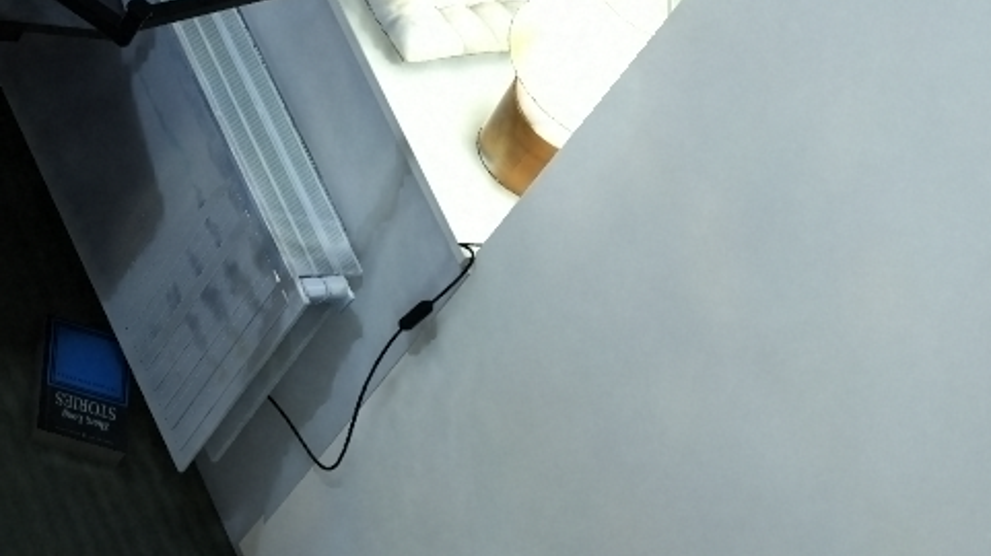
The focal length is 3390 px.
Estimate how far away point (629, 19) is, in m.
4.319
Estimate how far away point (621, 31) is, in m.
4.252
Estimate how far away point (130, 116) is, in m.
4.754
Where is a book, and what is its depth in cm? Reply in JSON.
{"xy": [85, 359], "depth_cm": 489.3}
